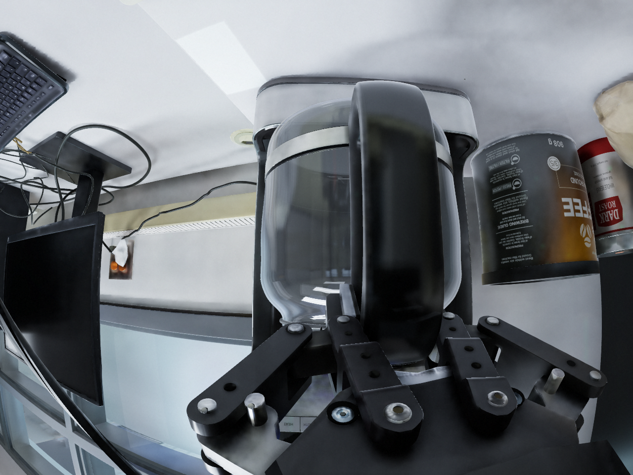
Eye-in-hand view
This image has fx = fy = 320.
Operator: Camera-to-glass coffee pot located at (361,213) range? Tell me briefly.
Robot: Around 16.5 cm.
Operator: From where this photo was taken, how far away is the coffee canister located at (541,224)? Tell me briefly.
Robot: Estimated at 28.1 cm.
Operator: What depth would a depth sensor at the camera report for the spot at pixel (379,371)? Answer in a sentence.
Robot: Its depth is about 8.1 cm.
